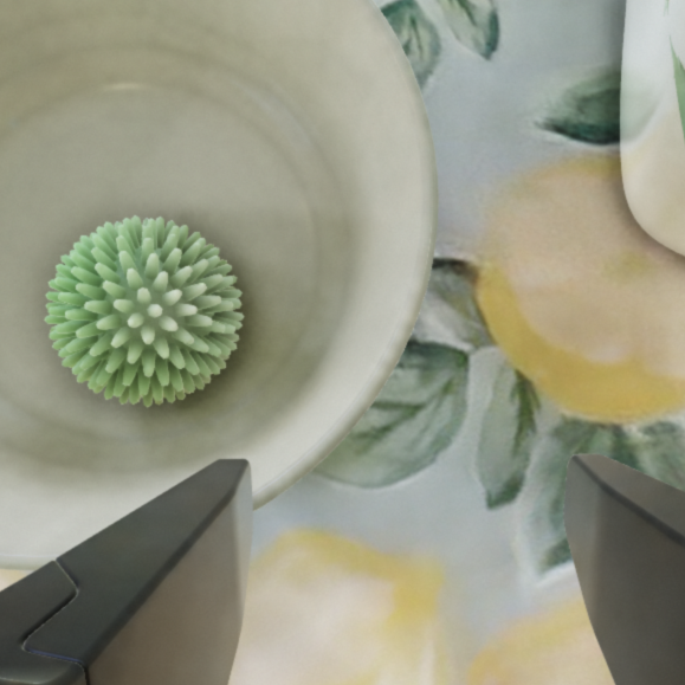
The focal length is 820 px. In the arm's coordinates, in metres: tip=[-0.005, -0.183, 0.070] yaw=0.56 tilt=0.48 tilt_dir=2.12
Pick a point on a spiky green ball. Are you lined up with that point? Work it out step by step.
Spiky green ball: at (109, 321)
Where the gripper would land: (377, 485)
Error right in the image ≈ -0.058 m
Error up in the image ≈ 0.036 m
Image right, in the arm's axes = (cos(yaw), sin(yaw)) = (cos(0.56), sin(0.56)) = (0.847, 0.531)
Image up, in the arm's axes = (-sin(yaw), cos(yaw)) = (-0.531, 0.847)
Move = error right × image right + error up × image up = -0.058 × (0.847, 0.531) + 0.036 × (-0.531, 0.847) = (-0.068, 0.000) m
Target = tip + move = (-0.005, -0.183) + (-0.068, 0.000) = (-0.073, -0.183) m
Distance to move = √((-0.068)² + 0.000²) = 0.068 m
Lined up (within 0.02 m)? 0.068 ≥ 0.02, so no
